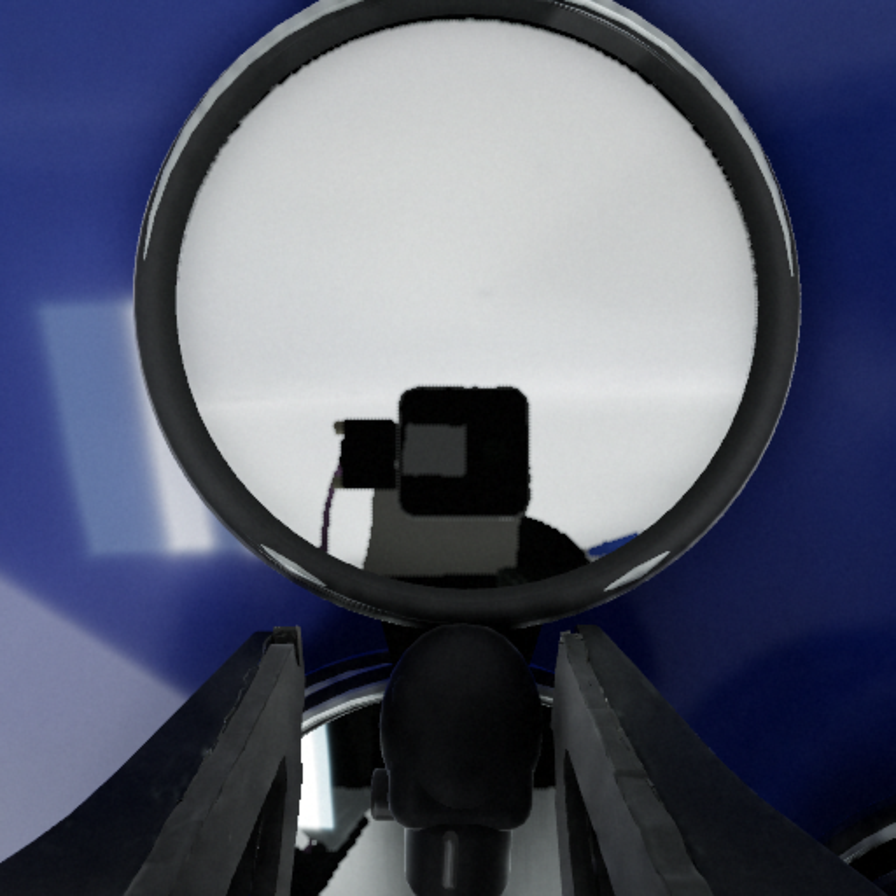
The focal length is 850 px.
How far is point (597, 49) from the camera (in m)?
0.106
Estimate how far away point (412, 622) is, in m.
0.098
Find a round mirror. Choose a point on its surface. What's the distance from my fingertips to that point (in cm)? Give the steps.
Where the fingertips would meet: at (428, 670), depth ≈ 9.9 cm
Round mirror: at (555, 235), depth ≈ 10.2 cm
Ahead = object depth − fingertip depth = 10.2 − 9.9 = 0.3 cm
Right of the fingertips ≈ 1.5 cm
Down from the fingertips ≈ -5.2 cm
Straight-line distance = √(ahead² + right² + down²) = √(0.3² + 1.5² + (-5.2)²) = 5.4 cm
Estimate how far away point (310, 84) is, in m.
0.104
